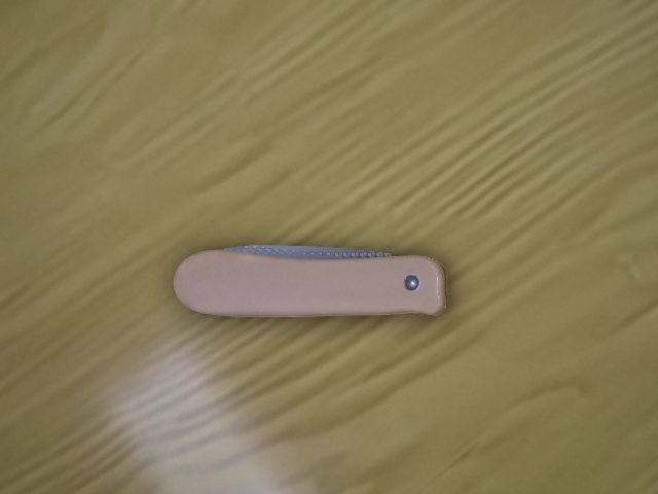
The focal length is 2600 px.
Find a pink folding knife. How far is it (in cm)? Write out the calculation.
Pixel: (288, 270)
Edges: (174, 280), (448, 280)
Size in the image = 448 - 174 = 274 px
Physical size ≈ 10.1 cm
Distance from the camera = focal length * physical size / size in the image = 2600 * 10.1 / 274 = 95.8 cm
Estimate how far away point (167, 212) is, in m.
0.950
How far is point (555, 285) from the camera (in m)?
0.903
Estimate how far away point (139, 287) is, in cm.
95.1
